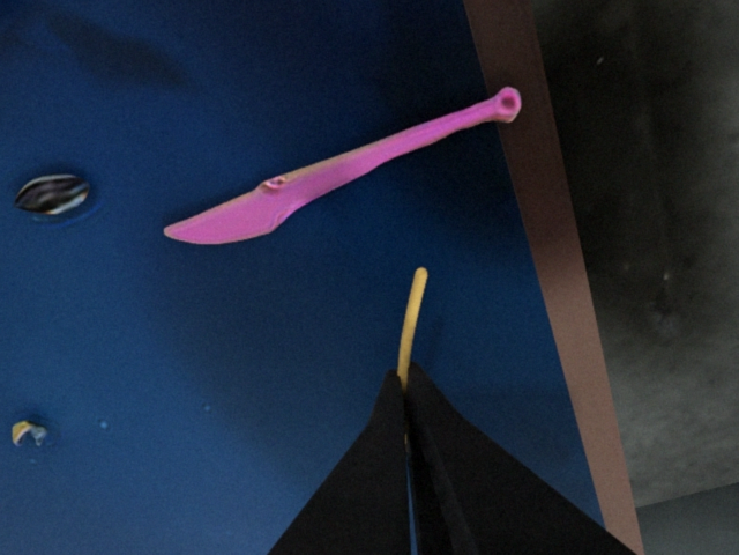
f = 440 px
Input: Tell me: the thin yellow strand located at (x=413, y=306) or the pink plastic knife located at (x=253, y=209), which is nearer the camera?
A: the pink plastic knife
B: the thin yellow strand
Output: B: the thin yellow strand
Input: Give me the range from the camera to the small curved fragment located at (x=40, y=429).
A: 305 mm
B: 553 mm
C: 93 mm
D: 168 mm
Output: D: 168 mm
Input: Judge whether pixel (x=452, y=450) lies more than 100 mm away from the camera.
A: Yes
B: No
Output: B: No
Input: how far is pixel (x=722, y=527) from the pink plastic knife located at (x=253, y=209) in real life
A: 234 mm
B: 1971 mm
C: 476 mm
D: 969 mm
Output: B: 1971 mm
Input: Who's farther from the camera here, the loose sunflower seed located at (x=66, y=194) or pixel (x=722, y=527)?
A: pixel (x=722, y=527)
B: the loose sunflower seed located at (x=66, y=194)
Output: A: pixel (x=722, y=527)
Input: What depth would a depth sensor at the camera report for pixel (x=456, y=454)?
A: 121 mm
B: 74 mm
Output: B: 74 mm
